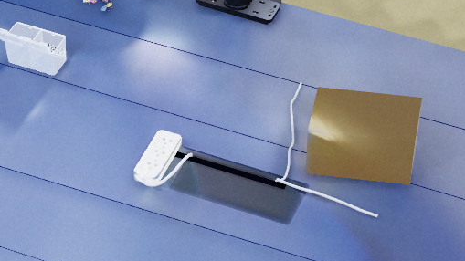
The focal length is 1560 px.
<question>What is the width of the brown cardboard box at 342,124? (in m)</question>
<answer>About 0.23 m, judging by the image.</answer>
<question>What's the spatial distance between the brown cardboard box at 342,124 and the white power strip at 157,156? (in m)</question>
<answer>Estimated: 0.41 m.</answer>
